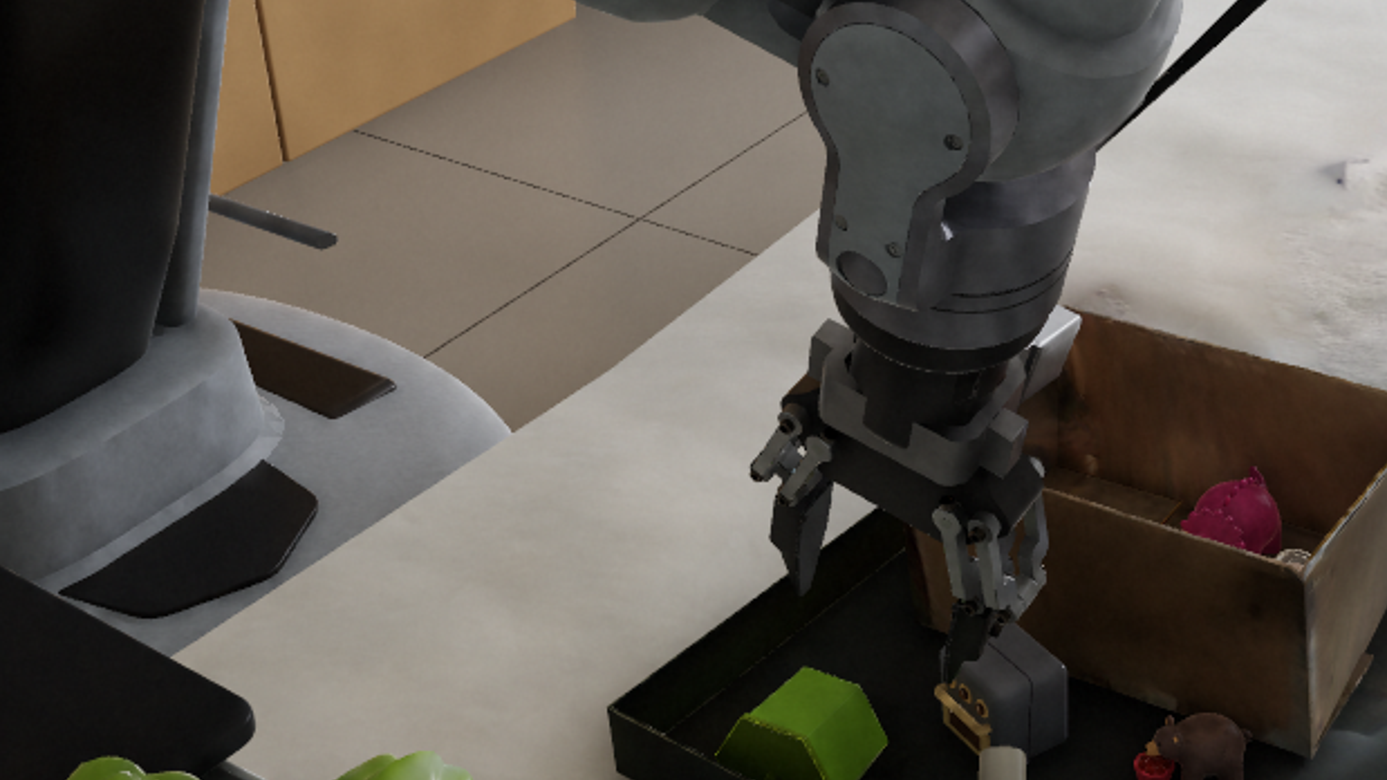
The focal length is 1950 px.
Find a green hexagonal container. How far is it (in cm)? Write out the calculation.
Location: (830, 700)
Opposite edges: (786, 683), (871, 762)
Apparent span = sqrt((871 - 786)^2 + (762 - 683)^2) = 116 px
Physical span ≈ 4.6 cm
Distance from the camera = focal length * physical span / apparent span = 1950 * 4.6 / 116 = 77.3 cm
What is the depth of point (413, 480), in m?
1.205
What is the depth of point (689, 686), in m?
0.840
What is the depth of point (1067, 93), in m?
0.496
